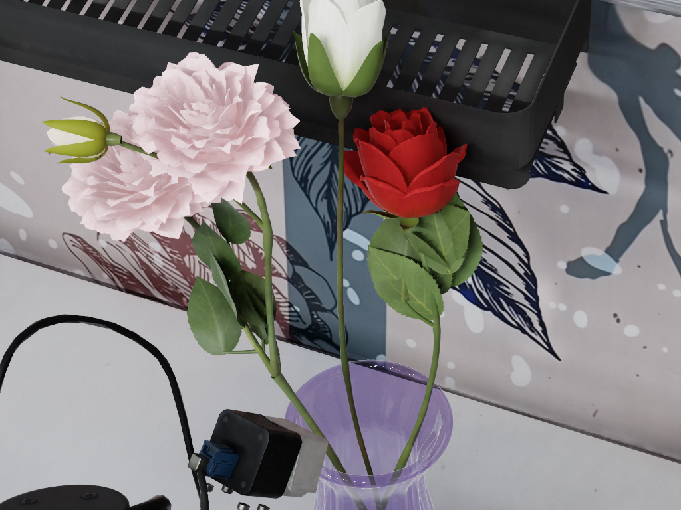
- distance from camera to the white rose near (x=333, y=61): 0.803 meters
- the red flower near (x=402, y=166) range from camera: 0.840 meters
- larger camera distance the pink flower spray near (x=123, y=169) or the spot at pixel (x=202, y=402): the spot at pixel (x=202, y=402)
- the spot at pixel (x=128, y=475) range from camera: 1.171 meters
- front-most of the spot at pixel (x=101, y=60), the spot at pixel (x=479, y=500): the spot at pixel (x=101, y=60)
- distance the spot at pixel (x=550, y=477) to the white rose near (x=333, y=61): 0.462 meters
- depth of the spot at pixel (x=344, y=85): 0.811 meters
